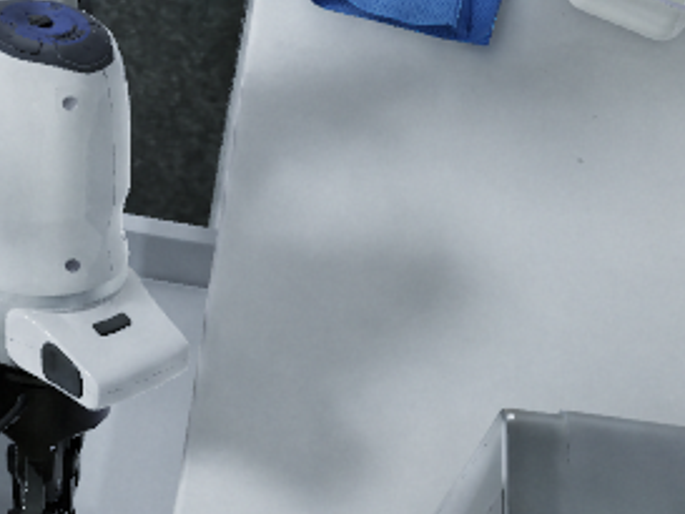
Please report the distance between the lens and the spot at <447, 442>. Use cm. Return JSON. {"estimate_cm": 86.9}
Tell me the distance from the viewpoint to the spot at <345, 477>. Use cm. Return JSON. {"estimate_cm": 84.5}
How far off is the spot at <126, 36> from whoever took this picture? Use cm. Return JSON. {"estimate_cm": 210.1}
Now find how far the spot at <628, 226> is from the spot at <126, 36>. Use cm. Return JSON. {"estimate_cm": 127.5}
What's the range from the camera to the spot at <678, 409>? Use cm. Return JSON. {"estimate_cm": 90.8}
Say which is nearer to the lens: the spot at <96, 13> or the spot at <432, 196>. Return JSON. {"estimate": "spot at <432, 196>"}
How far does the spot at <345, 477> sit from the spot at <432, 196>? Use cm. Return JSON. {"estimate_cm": 21.0}
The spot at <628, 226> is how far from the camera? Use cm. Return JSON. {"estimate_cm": 97.1}
